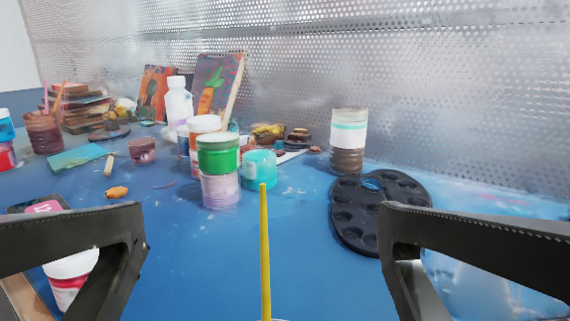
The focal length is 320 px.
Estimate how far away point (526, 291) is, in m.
0.32
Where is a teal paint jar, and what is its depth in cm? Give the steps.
Position in the image: (261, 159)
Edges: (243, 170), (275, 168)
Size in pixels = sqrt((275 - 243)^2 + (170 - 168)^2) = 32 px
True size ≈ 5.5 cm
Distance = focal length * true size / size in pixels = 320 * 5.5 / 32 = 55.0 cm
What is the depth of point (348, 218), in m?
0.45
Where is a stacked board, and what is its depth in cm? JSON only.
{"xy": [97, 101], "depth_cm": 100.4}
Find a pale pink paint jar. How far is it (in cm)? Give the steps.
Position in the image: (223, 184)
Edges: (201, 189), (240, 186)
Size in pixels = sqrt((240 - 201)^2 + (189 - 186)^2) = 39 px
True size ≈ 5.9 cm
Distance = focal length * true size / size in pixels = 320 * 5.9 / 39 = 48.4 cm
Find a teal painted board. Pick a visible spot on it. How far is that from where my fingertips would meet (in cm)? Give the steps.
Where the fingertips would meet: pixel (261, 223), depth ≈ 9.4 cm
Teal painted board: pixel (71, 162), depth ≈ 67.7 cm
Forward = object depth - fingertip depth = 67.7 - 9.4 = 58.3 cm
Right of the fingertips ≈ -40.5 cm
Down from the fingertips ≈ -3.8 cm
Straight-line distance = sqrt(forward^2 + right^2 + down^2) = sqrt(58.3^2 + (-40.5)^2 + (-3.8)^2) = 71.1 cm
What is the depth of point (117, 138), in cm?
85.3
